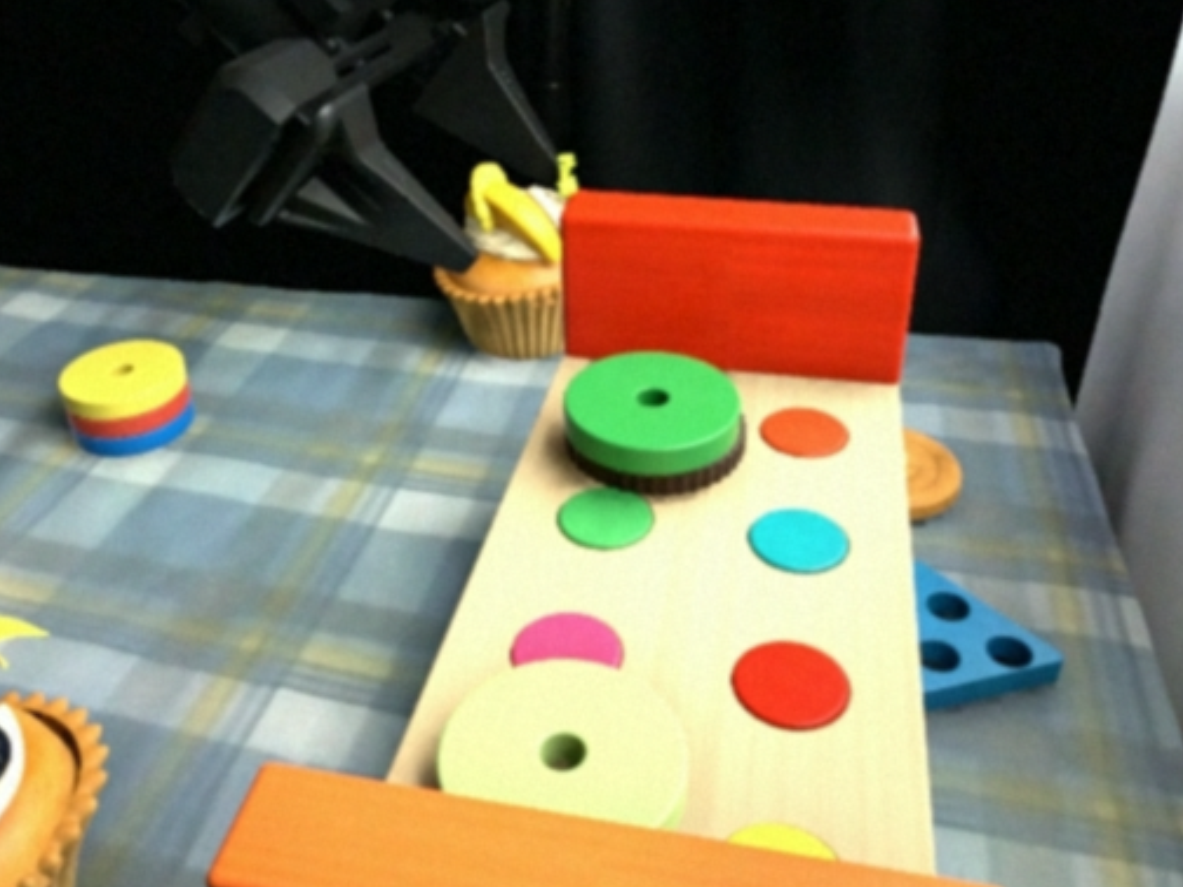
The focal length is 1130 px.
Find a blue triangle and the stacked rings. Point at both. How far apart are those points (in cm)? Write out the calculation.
Blue triangle: pixel (991, 630), depth: about 30.2 cm
Stacked rings: pixel (109, 395), depth: about 39.3 cm
Difference in the image plane: about 27.9 cm
Depth difference = 39.3 - 30.2 = 9.1 cm
Distance = sqrt(difference in the image plane^2 + depth difference^2) = sqrt(27.9^2 + 9.1^2) = 29.3 cm
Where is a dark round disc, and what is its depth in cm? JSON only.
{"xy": [618, 482], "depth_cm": 26.5}
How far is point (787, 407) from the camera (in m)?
0.298
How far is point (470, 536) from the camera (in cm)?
35.8
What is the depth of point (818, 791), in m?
0.194
